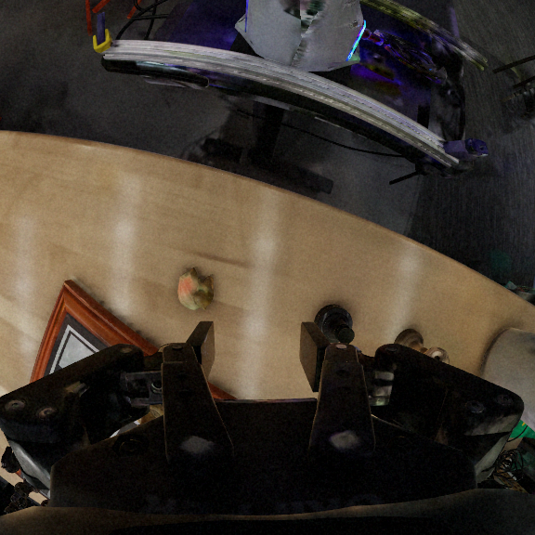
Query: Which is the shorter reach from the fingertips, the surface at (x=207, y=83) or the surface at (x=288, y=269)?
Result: surface at (x=288, y=269)
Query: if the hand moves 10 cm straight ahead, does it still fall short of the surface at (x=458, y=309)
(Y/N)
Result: N.
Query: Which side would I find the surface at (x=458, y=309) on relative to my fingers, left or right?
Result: right
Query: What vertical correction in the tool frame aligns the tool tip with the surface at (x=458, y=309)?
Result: Down 1.1 cm.
